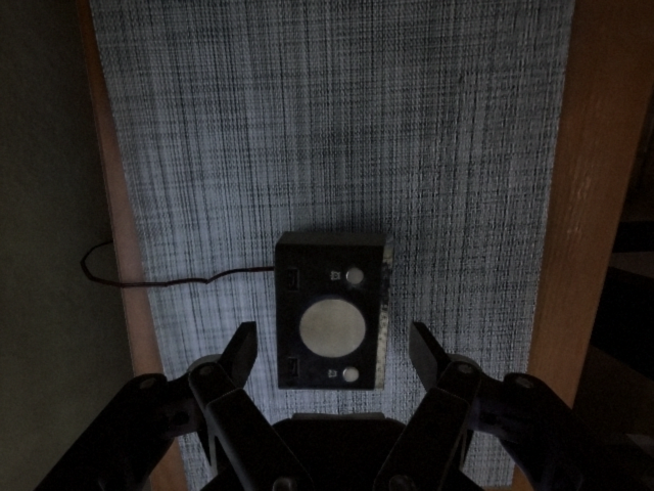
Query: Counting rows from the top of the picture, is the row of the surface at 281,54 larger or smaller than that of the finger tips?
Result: Smaller.
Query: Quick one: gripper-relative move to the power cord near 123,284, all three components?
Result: Left by 17.4 cm / up by 0.2 cm / forward by 6.3 cm.
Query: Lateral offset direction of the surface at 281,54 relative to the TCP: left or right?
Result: Left.
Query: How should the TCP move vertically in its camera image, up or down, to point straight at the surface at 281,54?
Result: Up.
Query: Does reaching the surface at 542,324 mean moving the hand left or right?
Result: Right.
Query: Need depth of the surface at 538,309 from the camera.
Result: 22.9 cm.
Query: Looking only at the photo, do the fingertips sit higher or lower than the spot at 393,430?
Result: Higher.
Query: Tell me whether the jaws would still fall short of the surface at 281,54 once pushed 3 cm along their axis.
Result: Yes.
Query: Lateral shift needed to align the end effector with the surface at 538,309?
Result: Right by 18.1 cm.
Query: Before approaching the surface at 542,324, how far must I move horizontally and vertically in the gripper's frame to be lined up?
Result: Right by 18.7 cm / down by 3.6 cm.
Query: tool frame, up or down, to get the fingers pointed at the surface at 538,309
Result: Down.
